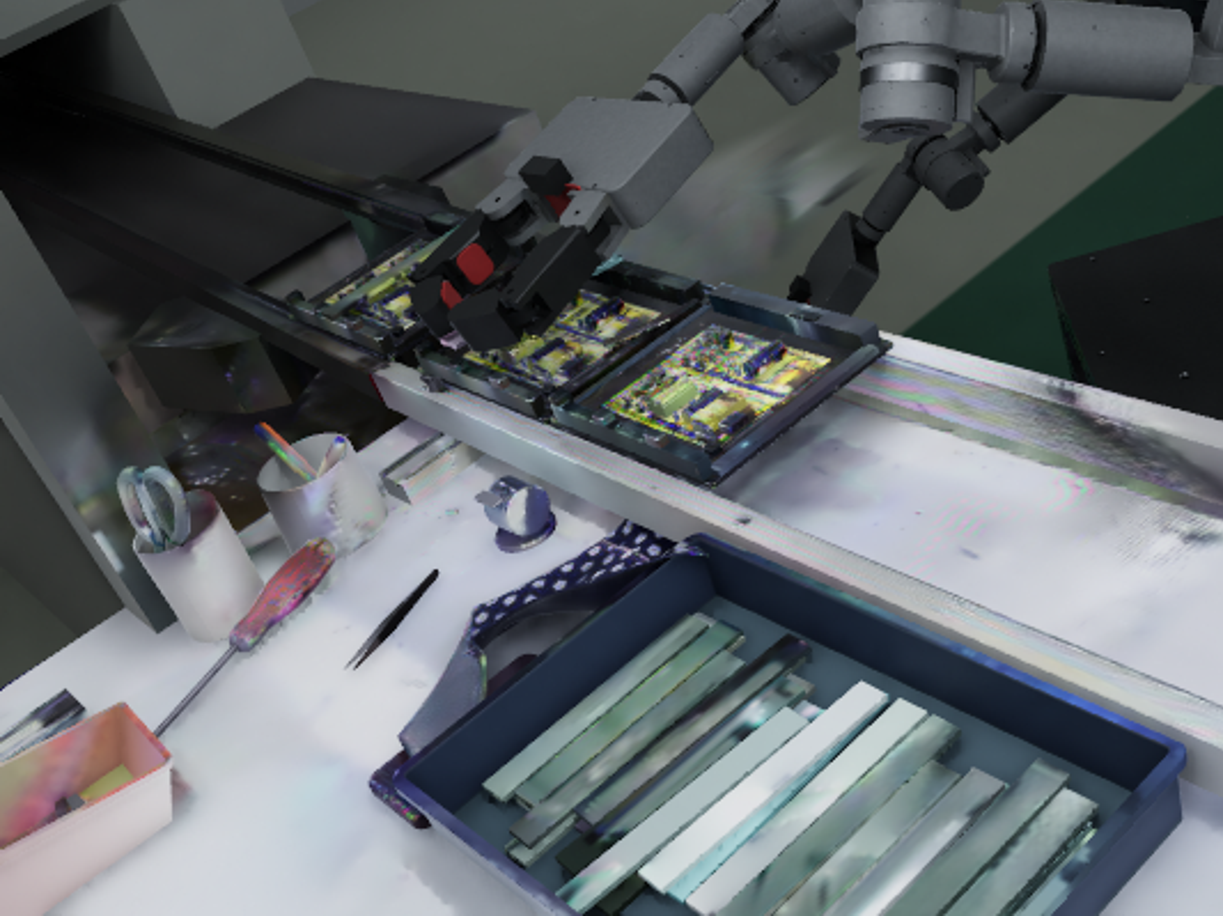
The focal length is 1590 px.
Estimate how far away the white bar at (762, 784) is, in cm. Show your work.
Real size ≈ 18.9 cm
Opposite edges: (649, 883), (873, 689)
Apparent size = √((873 - 649)² + (883 - 689)²) = 296 px
Distance = focal length × real size / apparent size = 1590 × 18.9 / 296 = 101.5 cm
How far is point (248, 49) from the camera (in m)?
2.544
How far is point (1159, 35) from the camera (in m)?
1.265
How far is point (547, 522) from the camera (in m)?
1.312
